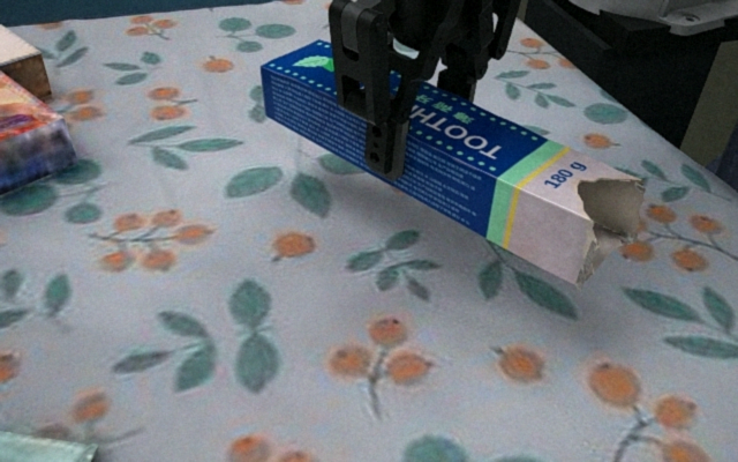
Question: What's the camera depth reading for the blue toothpaste box at (507, 203)?
Answer: 14.0 in

Question: Using depth, how far is the surface at (510, 169) from the blue toothpaste box at (507, 203)?
Answer: 0.7 in

Question: Checking: how far is the surface at (28, 452) from my camera right now?
Answer: 12.9 in

Question: Camera distance of the surface at (43, 445)?
Answer: 13.1 in

Question: In three-dimensional space, how far apart are the surface at (464, 179) and the surface at (567, 263)?
Answer: 2.6 in

